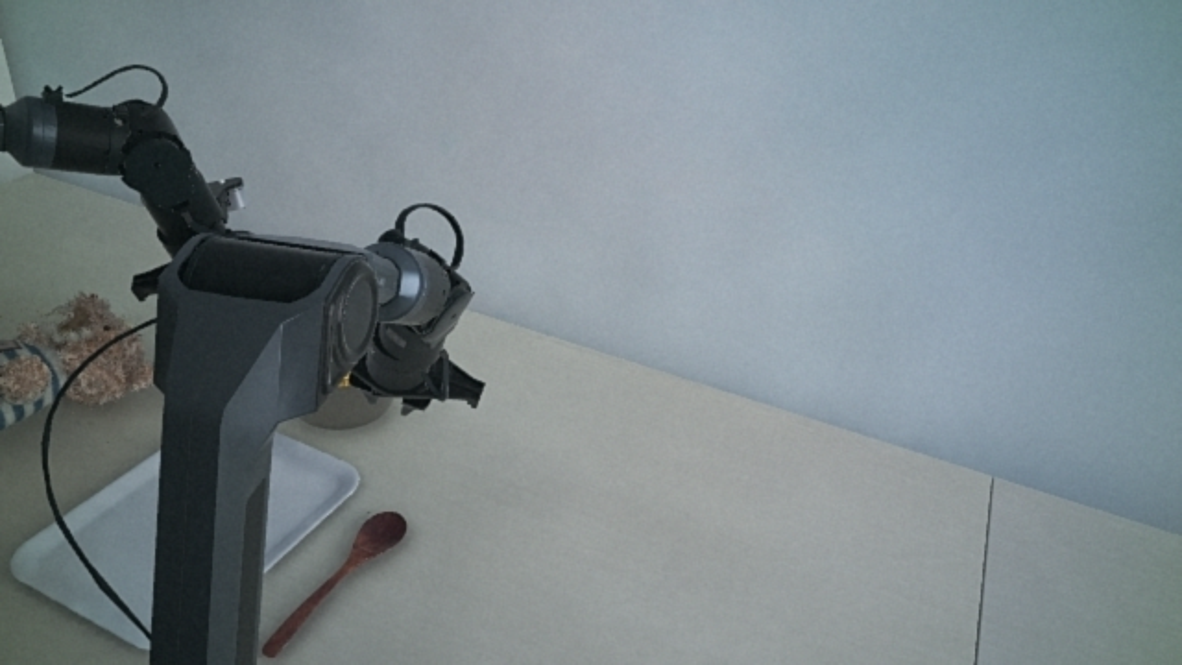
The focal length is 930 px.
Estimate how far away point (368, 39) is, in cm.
112.4
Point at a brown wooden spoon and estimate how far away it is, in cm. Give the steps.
Pixel: (385, 523)
Edges: (262, 652), (400, 513)
Size in pixels = sqrt((400 - 262)**2 + (652 - 513)**2) = 196 px
Actual size ~ 18.0 cm
Depth = focal length * actual size / size in pixels = 930 * 18.0 / 196 = 85.4 cm
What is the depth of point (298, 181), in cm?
127.6
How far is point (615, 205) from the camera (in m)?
1.095
